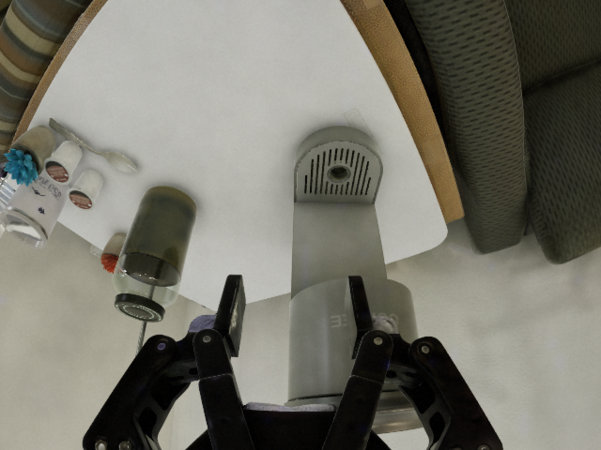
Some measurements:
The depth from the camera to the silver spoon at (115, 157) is 15 inches.
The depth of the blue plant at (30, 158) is 11 inches.
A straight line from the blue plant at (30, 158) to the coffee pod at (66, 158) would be 2 inches long.
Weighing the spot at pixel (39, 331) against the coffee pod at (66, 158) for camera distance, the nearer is the coffee pod at (66, 158).
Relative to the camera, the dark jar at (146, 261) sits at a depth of 13 inches.
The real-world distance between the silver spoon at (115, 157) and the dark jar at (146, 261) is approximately 6 inches.
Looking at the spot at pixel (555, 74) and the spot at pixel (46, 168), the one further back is the spot at pixel (555, 74).
